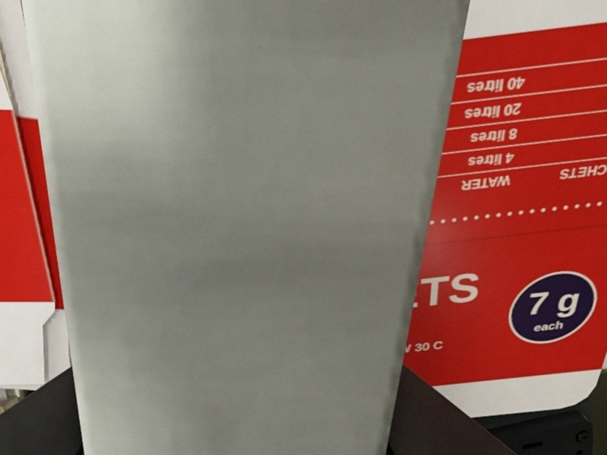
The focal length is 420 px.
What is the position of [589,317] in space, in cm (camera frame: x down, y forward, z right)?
(4.5, 23.1, 14.0)

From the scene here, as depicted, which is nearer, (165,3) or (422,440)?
(165,3)

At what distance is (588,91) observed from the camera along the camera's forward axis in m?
0.178

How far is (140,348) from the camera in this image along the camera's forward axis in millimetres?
34

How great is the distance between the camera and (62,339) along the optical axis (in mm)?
189

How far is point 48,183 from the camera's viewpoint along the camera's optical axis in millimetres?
28

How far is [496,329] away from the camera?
22.6 centimetres

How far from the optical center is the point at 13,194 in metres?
0.154

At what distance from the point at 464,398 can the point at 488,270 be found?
0.082 metres

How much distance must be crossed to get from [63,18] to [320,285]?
0.084 ft

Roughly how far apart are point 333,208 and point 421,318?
0.655 feet

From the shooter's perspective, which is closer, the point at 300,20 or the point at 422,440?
the point at 300,20

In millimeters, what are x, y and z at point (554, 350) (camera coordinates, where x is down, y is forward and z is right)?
(63, 238, 128)

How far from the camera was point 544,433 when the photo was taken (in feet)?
1.127

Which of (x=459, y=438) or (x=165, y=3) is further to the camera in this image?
(x=459, y=438)

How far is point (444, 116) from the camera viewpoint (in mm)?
29

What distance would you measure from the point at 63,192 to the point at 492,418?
15.42 inches

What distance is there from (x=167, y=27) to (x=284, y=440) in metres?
0.035

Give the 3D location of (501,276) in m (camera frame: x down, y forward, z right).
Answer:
(0.023, 0.212, 0.092)

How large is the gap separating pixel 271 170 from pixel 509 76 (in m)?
0.172

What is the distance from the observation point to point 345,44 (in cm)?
2.7
